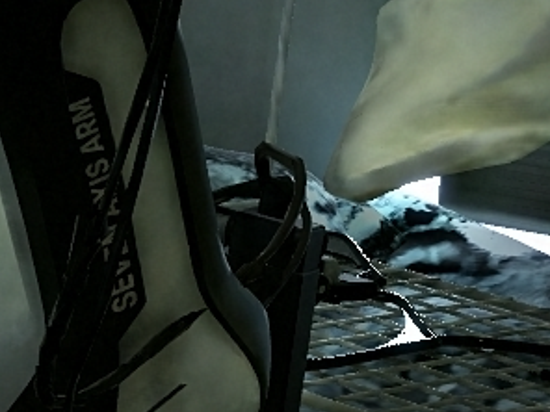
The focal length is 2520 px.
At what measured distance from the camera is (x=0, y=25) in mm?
680

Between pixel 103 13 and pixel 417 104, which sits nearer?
pixel 103 13

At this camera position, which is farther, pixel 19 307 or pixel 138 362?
pixel 19 307

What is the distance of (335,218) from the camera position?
2.017 m

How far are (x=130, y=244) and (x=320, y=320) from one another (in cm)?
56.6

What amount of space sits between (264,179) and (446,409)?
775 mm

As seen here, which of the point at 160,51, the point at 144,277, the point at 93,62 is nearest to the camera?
the point at 160,51

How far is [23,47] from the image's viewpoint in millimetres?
685

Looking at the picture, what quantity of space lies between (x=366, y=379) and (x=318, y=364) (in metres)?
0.568

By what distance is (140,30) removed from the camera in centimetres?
70.8

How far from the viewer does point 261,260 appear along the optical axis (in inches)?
32.20

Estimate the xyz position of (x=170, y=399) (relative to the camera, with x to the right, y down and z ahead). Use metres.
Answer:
(-0.033, 0.060, 0.785)

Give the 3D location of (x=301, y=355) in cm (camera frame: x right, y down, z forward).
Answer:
(1.0, 5.5, 93.1)

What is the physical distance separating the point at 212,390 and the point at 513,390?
415mm

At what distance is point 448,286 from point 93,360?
674 millimetres

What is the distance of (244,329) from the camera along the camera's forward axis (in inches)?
31.59

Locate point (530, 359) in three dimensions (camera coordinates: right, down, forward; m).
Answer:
(0.181, 0.109, 1.785)

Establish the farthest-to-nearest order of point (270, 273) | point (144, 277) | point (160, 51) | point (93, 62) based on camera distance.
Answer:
1. point (270, 273)
2. point (144, 277)
3. point (93, 62)
4. point (160, 51)

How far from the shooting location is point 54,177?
0.715 metres

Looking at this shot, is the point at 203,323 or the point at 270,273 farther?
the point at 270,273

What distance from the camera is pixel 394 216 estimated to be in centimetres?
219.7

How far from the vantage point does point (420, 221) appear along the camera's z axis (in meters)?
2.203

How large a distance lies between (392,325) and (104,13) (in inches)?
24.72
